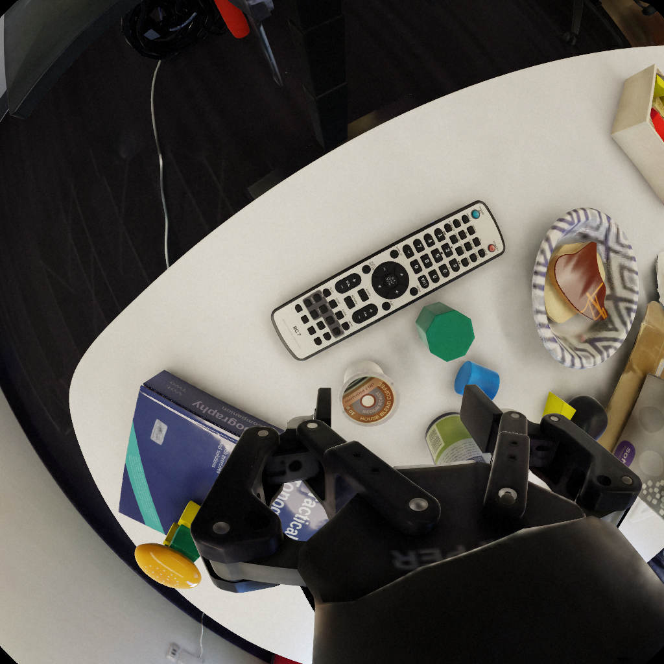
Question: Give me the direct distance from the green octagonal block at pixel (432, 323) to the brown toy at pixel (589, 292).
Answer: Somewhere around 17.7 cm.

Question: How far from the silver black remote at pixel (373, 279) is the small cup at pixel (368, 395)?
Answer: Estimated: 9.0 cm.

Question: Along the viewing direction, how far away is the green octagonal block at pixel (432, 323)?
Answer: The green octagonal block at pixel (432, 323) sits about 22.8 cm away.

Question: Which is farther out, the surface at (229, 407) or the small cup at pixel (368, 395)?
Answer: The surface at (229, 407), by depth.

